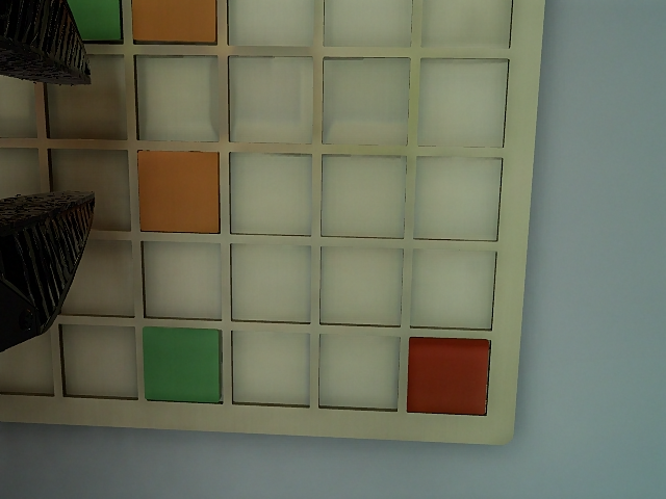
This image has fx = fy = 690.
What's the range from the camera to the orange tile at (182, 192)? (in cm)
Approximately 21.8 cm
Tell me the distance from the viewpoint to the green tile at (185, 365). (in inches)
Approximately 9.0 in
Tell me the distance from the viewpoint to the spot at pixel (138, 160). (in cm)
Approximately 21.7 cm
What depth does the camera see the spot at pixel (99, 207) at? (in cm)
Approximately 22.4 cm
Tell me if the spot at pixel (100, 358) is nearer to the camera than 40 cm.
Yes
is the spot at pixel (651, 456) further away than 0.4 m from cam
No
